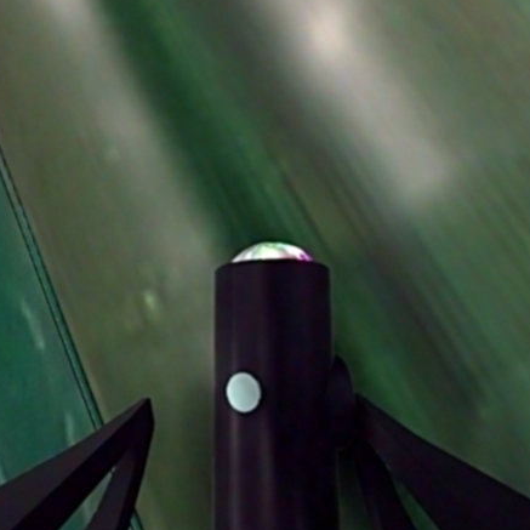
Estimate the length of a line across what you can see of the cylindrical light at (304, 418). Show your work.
Real size ≈ 4.6 cm
Endpoints: (213, 417), (356, 419)
Apparent size = √((356 - 213)² + (419 - 417)²) = 143 px
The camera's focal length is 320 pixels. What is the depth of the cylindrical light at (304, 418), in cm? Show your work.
Depth = focal length × real size / apparent size = 320 × 4.6 / 143 = 10.3 cm
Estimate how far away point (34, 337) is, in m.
0.160
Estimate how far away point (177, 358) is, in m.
0.148
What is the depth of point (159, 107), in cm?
16.7
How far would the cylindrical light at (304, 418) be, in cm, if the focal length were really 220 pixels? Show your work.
Depth = focal length × real size / apparent size = 220 × 4.6 / 143 = 7.1 cm
